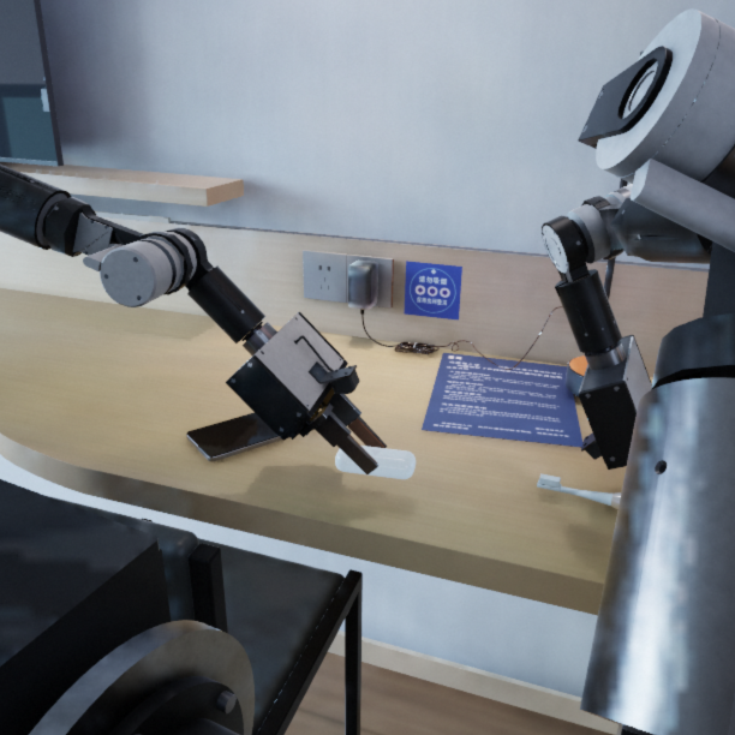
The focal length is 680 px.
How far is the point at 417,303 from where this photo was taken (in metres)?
1.169

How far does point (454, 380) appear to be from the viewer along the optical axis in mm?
1056

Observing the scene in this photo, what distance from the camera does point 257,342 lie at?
70.5cm

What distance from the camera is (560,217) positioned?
65.3cm

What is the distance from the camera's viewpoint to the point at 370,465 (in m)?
0.724

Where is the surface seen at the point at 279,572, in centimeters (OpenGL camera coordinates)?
(-14.9, -34.5, -114.4)

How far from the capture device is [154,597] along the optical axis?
0.382 metres

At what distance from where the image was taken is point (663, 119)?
29.2 centimetres

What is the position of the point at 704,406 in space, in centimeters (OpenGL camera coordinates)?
(12.5, -1.5, -25.2)

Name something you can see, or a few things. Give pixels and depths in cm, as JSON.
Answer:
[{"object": "blue instruction leaflet", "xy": [529, 414], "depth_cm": 95.0}, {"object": "charger plug", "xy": [368, 281], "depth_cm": 112.8}, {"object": "black smartphone", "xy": [223, 438], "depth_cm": 86.3}, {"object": "dark panel", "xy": [48, 75], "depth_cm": 114.1}, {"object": "wall socket", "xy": [312, 273], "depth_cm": 120.8}]

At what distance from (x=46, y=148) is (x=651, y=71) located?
1.140 m

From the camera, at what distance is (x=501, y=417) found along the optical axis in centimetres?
94.2

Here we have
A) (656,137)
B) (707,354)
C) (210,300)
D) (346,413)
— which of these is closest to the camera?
(707,354)

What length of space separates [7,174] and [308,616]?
74.2cm

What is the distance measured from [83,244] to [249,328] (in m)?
0.181

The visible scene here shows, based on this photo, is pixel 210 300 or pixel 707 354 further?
pixel 210 300

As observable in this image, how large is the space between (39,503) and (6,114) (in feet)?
3.418

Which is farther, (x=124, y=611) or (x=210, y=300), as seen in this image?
(x=210, y=300)
